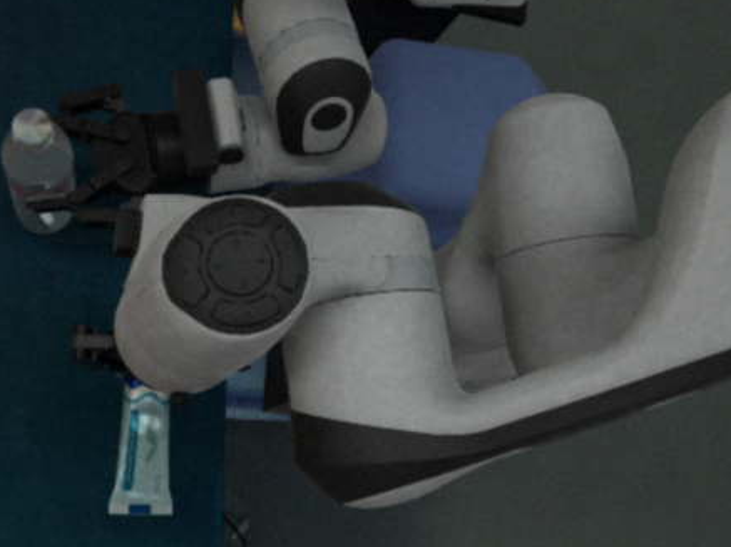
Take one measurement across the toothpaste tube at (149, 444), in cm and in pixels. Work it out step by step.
True span ≈ 4.0 cm
Opposite edges: (119, 444), (168, 444)
Span in pixels = 168 - 119 = 49 px
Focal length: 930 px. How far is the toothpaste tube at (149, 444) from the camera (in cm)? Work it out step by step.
Distance = focal length × true span / span in pixels = 930 × 4.0 / 49 = 75.9 cm
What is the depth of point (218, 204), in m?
0.46
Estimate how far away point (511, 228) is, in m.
0.71
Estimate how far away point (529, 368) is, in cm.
69.9
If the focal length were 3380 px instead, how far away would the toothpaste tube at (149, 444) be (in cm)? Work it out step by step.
Distance = focal length × true span / span in pixels = 3380 × 4.0 / 49 = 275.9 cm
